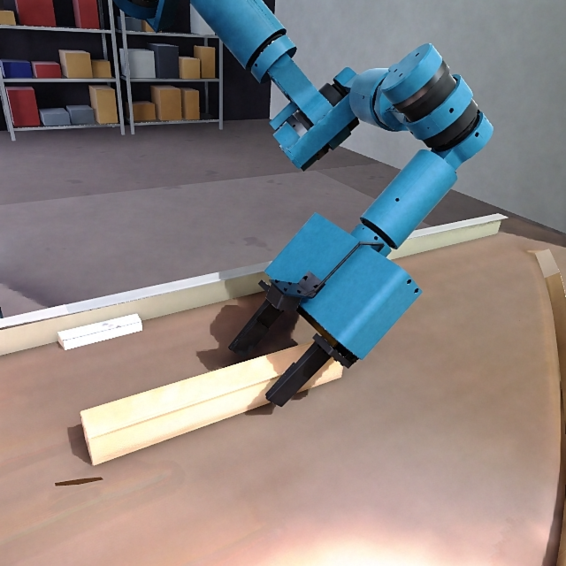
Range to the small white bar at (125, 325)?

0.548 m.

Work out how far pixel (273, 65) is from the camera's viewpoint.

0.684 m.

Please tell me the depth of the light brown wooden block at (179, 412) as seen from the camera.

0.413 m.

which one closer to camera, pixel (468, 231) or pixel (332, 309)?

Pixel (332, 309).

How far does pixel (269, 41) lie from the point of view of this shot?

0.675 m.

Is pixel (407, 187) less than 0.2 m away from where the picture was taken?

No.

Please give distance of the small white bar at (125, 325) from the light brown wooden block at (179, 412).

0.176 m.

